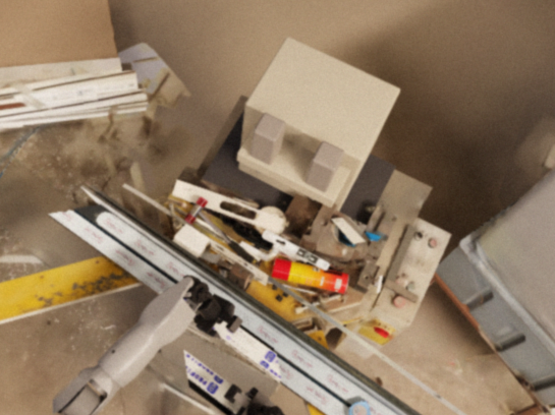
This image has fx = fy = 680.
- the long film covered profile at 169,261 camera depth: 214 cm
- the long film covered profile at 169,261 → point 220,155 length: 43 cm
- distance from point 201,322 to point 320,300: 40 cm
